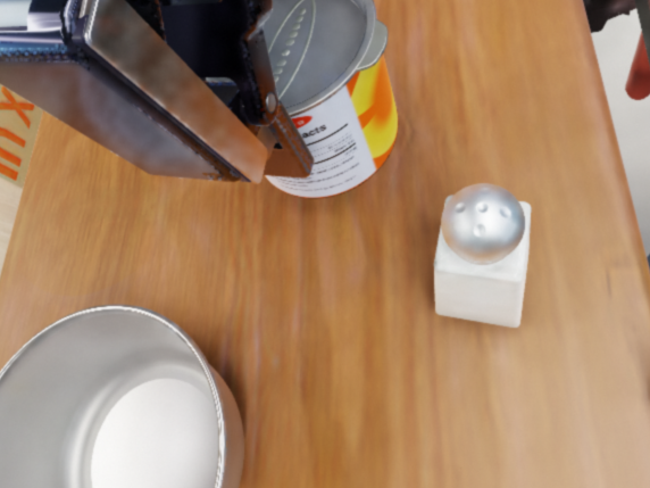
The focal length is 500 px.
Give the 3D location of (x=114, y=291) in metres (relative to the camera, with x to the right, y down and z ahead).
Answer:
(-0.116, 0.026, 0.276)

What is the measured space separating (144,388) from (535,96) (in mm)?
242

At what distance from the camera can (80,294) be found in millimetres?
282

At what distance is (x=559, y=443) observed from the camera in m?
0.192

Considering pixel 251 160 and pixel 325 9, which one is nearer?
pixel 251 160

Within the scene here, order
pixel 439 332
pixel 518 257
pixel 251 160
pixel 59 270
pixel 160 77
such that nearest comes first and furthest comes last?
1. pixel 160 77
2. pixel 251 160
3. pixel 518 257
4. pixel 439 332
5. pixel 59 270

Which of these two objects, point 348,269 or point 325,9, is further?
point 348,269

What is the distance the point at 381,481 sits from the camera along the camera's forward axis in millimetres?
205

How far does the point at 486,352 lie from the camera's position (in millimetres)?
211

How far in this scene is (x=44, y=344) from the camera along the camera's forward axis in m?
0.220

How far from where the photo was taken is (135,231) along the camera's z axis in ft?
0.943

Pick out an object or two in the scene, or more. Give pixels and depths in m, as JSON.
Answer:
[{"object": "white block", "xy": [491, 265], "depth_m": 0.167}]

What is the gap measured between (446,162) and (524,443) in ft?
0.430

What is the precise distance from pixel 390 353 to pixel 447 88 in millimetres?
142

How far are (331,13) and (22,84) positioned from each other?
114 millimetres

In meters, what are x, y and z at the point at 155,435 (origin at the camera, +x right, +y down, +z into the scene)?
(-0.080, 0.090, 0.237)

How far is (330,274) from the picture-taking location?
0.244 meters

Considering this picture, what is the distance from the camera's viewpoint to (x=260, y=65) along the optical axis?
127 mm
